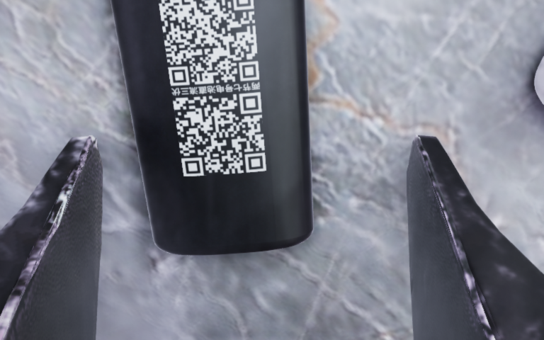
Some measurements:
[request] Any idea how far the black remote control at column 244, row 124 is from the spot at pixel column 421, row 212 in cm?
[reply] 4.2 cm.
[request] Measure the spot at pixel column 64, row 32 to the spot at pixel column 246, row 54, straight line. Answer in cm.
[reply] 4.5 cm.
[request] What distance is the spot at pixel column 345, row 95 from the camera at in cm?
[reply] 14.9 cm.
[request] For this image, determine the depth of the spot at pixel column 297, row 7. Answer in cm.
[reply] 12.7 cm.
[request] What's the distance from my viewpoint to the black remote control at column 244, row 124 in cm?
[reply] 13.6 cm.
